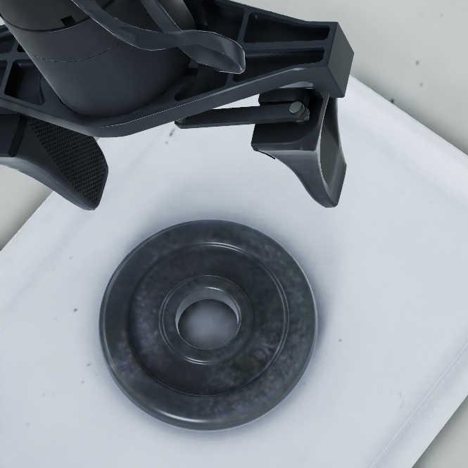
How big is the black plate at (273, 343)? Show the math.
True size ≈ 9.3 cm
Edges: (97, 325), (317, 325)
Size in pixels = 317 − 97 = 220 px
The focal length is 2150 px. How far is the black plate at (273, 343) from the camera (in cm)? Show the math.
Depth = focal length × true size / size in pixels = 2150 × 9.3 / 220 = 90.9 cm
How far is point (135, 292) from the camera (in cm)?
91.8
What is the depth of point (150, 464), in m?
0.90
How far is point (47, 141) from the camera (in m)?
0.84
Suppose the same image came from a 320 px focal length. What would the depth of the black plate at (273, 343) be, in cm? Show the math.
Depth = focal length × true size / size in pixels = 320 × 9.3 / 220 = 13.5 cm
